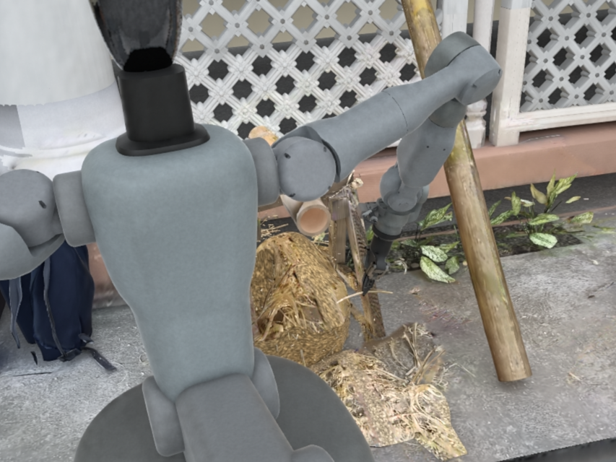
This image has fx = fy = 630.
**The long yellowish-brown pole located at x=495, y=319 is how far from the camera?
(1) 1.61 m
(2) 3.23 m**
1

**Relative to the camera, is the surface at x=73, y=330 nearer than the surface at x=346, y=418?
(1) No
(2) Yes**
1

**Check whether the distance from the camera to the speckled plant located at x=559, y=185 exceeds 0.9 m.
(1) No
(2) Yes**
2

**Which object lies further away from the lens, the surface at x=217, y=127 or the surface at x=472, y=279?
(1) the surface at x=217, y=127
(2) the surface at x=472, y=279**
2

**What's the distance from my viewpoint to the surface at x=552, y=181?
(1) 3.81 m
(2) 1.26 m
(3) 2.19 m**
3

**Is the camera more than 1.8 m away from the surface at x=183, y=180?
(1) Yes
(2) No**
2

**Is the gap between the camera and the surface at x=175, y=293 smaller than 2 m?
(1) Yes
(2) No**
1

